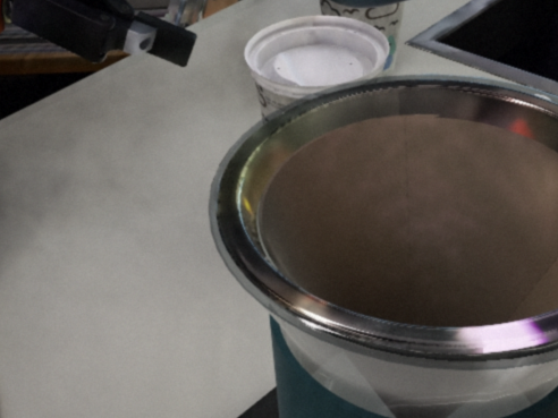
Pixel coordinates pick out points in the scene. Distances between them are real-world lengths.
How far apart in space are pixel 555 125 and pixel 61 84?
0.926m

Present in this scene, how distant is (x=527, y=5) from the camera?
2.869 feet

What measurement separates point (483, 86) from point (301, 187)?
0.062 m

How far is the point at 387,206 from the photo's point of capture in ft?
0.804

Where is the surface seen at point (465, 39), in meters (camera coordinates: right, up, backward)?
(0.189, 0.173, -0.801)

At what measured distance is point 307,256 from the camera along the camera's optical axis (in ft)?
0.741

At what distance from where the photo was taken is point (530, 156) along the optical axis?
0.228m

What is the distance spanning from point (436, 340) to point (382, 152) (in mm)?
92

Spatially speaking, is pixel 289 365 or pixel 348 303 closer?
pixel 289 365

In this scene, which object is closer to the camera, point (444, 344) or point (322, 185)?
point (444, 344)

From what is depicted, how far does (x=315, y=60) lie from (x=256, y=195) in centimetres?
32.8

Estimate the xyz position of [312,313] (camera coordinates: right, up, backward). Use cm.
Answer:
(0.7, -2.2, -16.8)

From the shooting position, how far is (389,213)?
246 millimetres

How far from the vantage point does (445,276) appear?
0.817 feet

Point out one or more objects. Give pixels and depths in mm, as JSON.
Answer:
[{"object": "metal filter", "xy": [434, 239], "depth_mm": 247}, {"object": "white lid", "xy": [335, 48], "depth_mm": 541}]

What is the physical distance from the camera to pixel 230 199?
0.201 meters

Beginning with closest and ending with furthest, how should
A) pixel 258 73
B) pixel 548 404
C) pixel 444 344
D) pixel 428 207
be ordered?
pixel 444 344
pixel 548 404
pixel 428 207
pixel 258 73

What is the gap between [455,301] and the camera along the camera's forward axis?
0.817 feet
